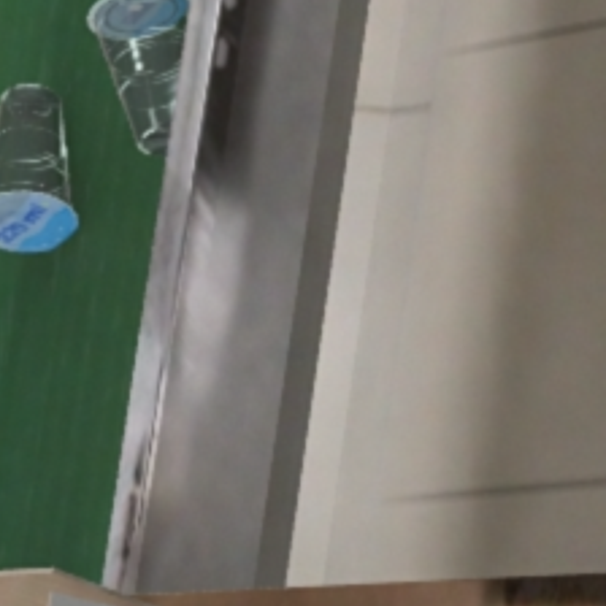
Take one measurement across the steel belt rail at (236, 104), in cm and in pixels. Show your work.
Real size ≈ 8.4 cm
Edge pixels: (175, 95), (321, 117)
Size in pixels = √((321 - 175)² + (117 - 95)²) = 148 px
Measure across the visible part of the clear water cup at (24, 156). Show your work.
Real size ≈ 10.0 cm
Edge pixels: (24, 83), (24, 250)
Size in pixels = 250 - 83 = 167 px
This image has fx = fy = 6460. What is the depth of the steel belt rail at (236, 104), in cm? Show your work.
Depth = focal length × real size / size in pixels = 6460 × 8.4 / 148 = 366.6 cm
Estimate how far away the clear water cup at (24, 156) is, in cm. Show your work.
Depth = focal length × real size / size in pixels = 6460 × 10.0 / 167 = 386.8 cm
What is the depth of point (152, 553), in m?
3.581
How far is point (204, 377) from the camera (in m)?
3.608
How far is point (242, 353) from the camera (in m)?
3.621
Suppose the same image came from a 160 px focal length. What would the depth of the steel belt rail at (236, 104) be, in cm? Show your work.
Depth = focal length × real size / size in pixels = 160 × 8.4 / 148 = 9.1 cm
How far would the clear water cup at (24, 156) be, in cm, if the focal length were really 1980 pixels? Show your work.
Depth = focal length × real size / size in pixels = 1980 × 10.0 / 167 = 118.6 cm
